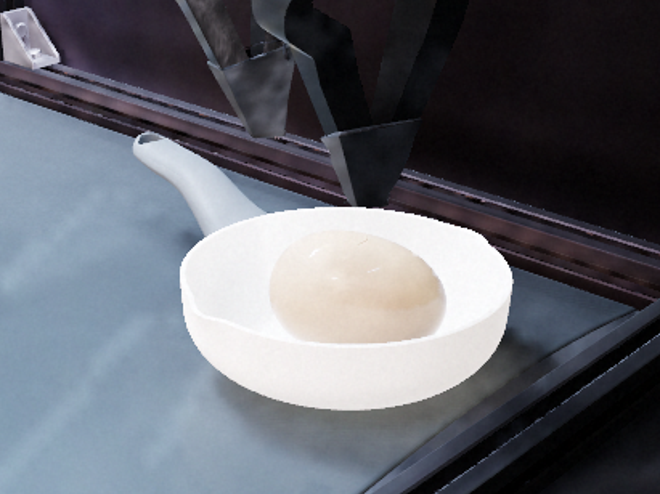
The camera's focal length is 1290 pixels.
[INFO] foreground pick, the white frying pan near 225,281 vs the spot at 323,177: The white frying pan near 225,281.
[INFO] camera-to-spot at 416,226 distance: 482 mm.
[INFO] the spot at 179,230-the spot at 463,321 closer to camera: The spot at 463,321.
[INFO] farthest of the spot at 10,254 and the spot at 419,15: The spot at 10,254.
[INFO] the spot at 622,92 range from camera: 496 mm.
